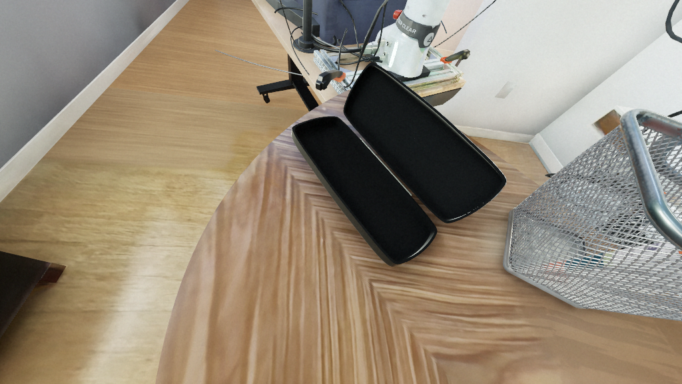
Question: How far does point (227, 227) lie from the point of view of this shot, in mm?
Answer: 171

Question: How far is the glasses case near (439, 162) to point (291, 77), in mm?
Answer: 1724

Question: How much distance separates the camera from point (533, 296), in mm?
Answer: 174

